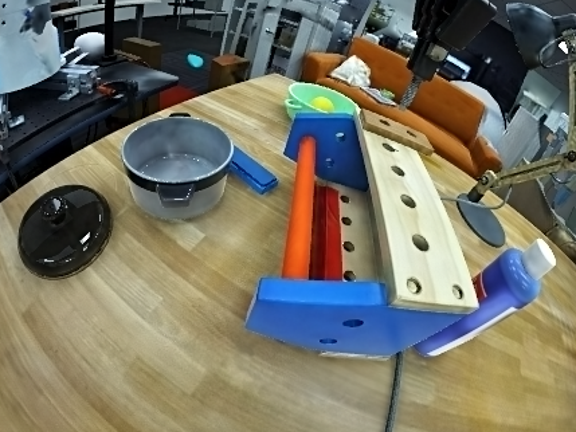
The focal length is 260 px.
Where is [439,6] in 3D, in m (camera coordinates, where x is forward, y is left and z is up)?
(0.147, -0.135, 0.183)

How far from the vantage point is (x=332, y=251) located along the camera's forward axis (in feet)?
0.906

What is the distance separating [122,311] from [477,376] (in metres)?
0.383

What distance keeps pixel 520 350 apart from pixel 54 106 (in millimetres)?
883

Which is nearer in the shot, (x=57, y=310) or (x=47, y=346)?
(x=47, y=346)

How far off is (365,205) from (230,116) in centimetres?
28.5

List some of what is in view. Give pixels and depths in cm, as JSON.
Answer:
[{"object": "grey power cord", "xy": [398, 366], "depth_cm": 20.5}, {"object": "desk lamp", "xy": [529, 31], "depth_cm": 24.1}, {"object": "grey pot", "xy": [180, 150], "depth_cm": 32.1}, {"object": "black pot lid", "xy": [61, 247], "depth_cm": 17.7}]

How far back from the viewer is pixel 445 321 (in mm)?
144

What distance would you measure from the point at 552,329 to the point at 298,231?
21.97 inches

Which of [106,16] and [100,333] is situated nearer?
[100,333]

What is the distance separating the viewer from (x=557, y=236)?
1.685 ft

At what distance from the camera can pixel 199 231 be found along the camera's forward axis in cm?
26.1

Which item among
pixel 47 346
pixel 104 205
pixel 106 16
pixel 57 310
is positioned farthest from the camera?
pixel 106 16

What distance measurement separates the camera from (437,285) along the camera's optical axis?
133 mm

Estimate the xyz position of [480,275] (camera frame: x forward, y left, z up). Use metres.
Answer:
(0.173, -0.160, -0.053)

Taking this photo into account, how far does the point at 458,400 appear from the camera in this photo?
0.189 m

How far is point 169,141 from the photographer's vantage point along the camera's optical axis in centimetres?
30.4

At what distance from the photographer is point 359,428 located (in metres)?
0.164
